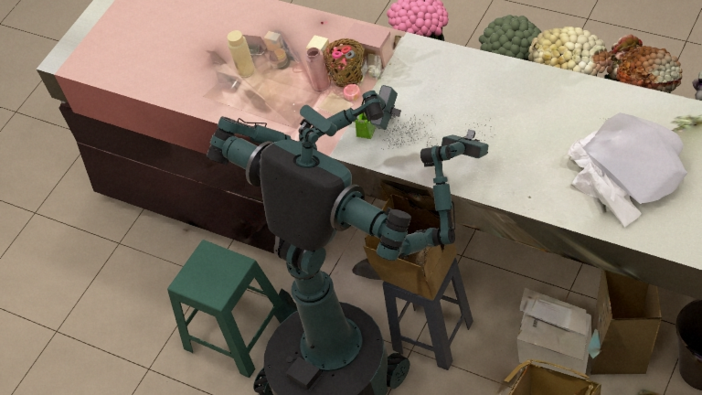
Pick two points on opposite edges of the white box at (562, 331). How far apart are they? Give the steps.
Physical size ≈ 31.2 cm
Edge pixels: (521, 325), (599, 338)
Size in pixels = √((599 − 521)² + (338 − 325)²) = 79 px
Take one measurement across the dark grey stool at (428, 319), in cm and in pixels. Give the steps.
Physical size ≈ 34.3 cm
Edge pixels: (390, 330), (469, 309)
Size in pixels = √((469 − 390)² + (330 − 309)²) = 82 px
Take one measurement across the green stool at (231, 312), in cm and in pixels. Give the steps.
Physical size ≈ 44.7 cm
Edge pixels: (177, 274), (261, 334)
Size in pixels = √((261 − 177)² + (334 − 274)²) = 103 px
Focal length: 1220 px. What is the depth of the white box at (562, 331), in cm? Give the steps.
Distance from the camera = focal length × physical size ÷ size in pixels = 1220 × 31.2 ÷ 79 = 481.8 cm
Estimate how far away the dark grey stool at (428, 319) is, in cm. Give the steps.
Distance from the camera = focal length × physical size ÷ size in pixels = 1220 × 34.3 ÷ 82 = 510.3 cm
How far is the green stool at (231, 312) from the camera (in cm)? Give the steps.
Distance from the camera = focal length × physical size ÷ size in pixels = 1220 × 44.7 ÷ 103 = 529.5 cm
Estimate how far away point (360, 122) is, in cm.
463.0
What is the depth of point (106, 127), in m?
5.35
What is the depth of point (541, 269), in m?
5.22
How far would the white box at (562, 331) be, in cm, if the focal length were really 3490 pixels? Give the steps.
Distance from the camera = focal length × physical size ÷ size in pixels = 3490 × 31.2 ÷ 79 = 1378.3 cm
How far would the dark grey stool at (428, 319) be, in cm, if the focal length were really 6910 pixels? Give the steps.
Distance from the camera = focal length × physical size ÷ size in pixels = 6910 × 34.3 ÷ 82 = 2890.4 cm
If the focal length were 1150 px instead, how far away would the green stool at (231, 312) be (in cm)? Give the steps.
Distance from the camera = focal length × physical size ÷ size in pixels = 1150 × 44.7 ÷ 103 = 499.1 cm
